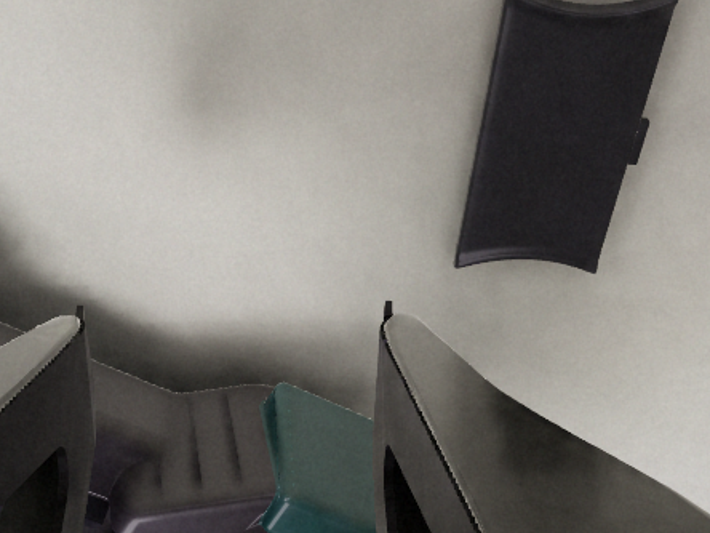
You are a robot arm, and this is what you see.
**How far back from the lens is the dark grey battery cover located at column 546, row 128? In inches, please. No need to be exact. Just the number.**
7

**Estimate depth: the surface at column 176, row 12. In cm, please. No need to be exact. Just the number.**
16

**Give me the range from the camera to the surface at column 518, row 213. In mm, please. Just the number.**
187

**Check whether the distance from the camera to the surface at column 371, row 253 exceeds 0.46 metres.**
No

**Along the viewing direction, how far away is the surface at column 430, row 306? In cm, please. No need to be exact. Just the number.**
21

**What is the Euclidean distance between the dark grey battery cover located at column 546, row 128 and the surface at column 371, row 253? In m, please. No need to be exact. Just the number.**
0.04

